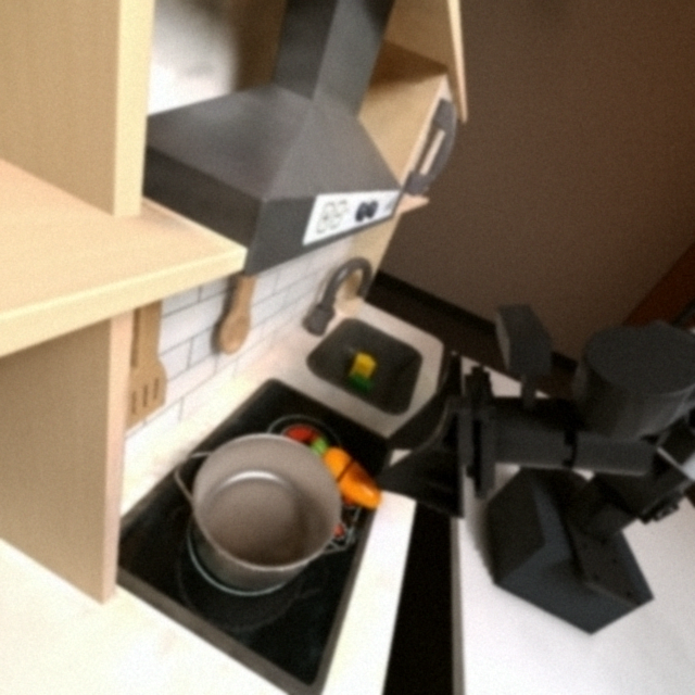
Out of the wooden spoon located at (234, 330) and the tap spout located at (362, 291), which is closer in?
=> Looks like the wooden spoon.
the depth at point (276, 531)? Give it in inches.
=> Depth: 12.4 inches.
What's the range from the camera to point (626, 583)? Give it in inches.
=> Around 16.3 inches.
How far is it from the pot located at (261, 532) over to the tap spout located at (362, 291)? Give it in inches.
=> ~18.8 inches
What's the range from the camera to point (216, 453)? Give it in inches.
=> The camera is 11.8 inches from point (216, 453).
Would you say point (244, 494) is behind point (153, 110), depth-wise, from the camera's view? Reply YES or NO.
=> YES.
